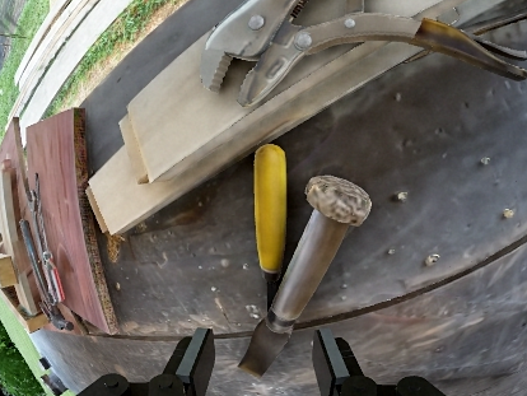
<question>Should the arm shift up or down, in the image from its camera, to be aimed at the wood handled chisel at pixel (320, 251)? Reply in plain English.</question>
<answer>Looks like up.</answer>
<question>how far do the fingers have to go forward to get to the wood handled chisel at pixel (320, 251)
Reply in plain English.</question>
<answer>Around 8.0 centimetres to go.</answer>
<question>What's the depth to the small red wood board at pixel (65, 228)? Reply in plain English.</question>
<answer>Its depth is about 32.4 centimetres.</answer>
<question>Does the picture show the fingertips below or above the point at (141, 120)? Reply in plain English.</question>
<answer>In the picture, the fingertips are below the point at (141, 120).</answer>
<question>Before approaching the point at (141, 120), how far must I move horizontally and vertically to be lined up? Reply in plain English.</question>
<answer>Needs 11.2 centimetres left and 12.7 centimetres up to point at the point at (141, 120).</answer>
